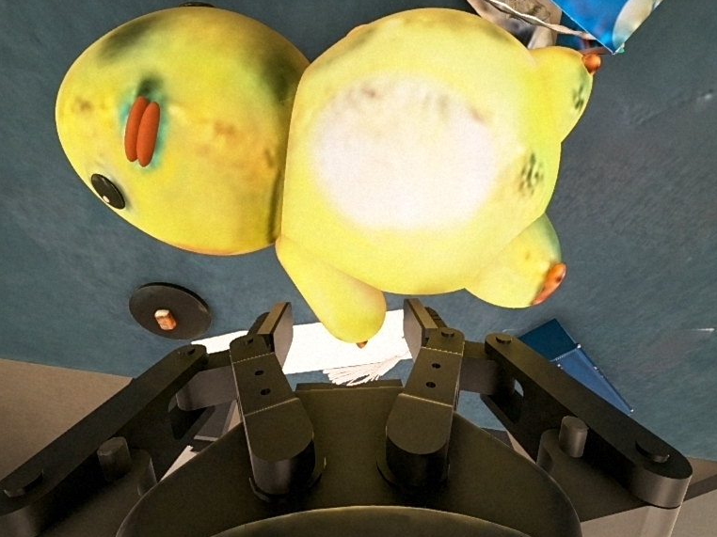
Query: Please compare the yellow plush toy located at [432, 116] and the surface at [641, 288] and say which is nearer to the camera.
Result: The yellow plush toy located at [432, 116]
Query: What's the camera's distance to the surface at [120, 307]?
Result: 0.261 metres
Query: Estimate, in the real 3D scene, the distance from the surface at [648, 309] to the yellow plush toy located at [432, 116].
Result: 0.326 metres
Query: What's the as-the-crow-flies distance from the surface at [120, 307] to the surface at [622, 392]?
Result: 0.552 metres
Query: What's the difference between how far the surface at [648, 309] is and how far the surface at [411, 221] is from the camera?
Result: 0.179 metres
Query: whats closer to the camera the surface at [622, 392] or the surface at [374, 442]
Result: The surface at [374, 442]
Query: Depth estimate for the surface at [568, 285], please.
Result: 0.263 metres
